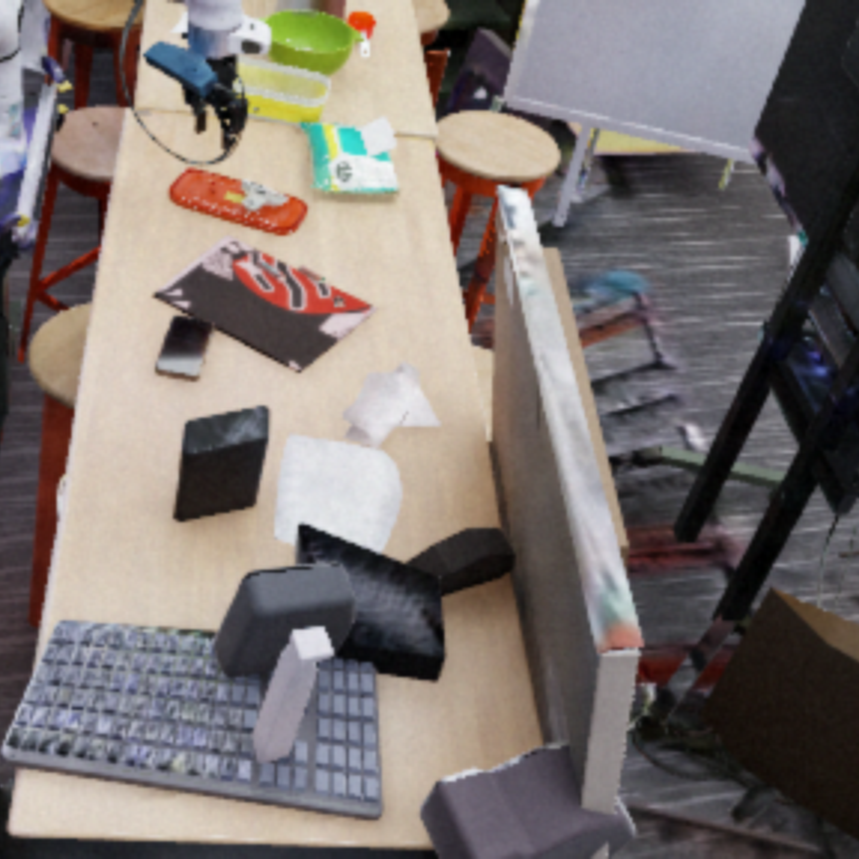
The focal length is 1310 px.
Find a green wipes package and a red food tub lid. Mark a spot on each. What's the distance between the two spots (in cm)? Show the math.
Green wipes package: pixel (341, 159), depth ≈ 235.1 cm
Red food tub lid: pixel (186, 195), depth ≈ 226.5 cm
Offset in the image plane ≈ 28.2 cm
Depth offset = 235.1 - 226.5 = 8.6 cm
Straight-line distance = √(offset in the image plane² + depth offset²) = √(28.2² + 8.6²) = 29.5 cm
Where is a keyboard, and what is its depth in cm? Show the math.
Location: (165, 717)
Opposite edges: (28, 686), (378, 738)
Span in pixels = √((378 - 28)² + (738 - 686)²) = 354 px
Physical span ≈ 39.9 cm
Distance = focal length × physical span / span in pixels = 1310 × 39.9 / 354 = 147.7 cm
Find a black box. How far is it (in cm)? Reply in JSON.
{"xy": [231, 448], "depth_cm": 164.4}
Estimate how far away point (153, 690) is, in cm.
149.5
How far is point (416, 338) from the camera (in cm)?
207.2
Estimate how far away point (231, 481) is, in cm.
169.2
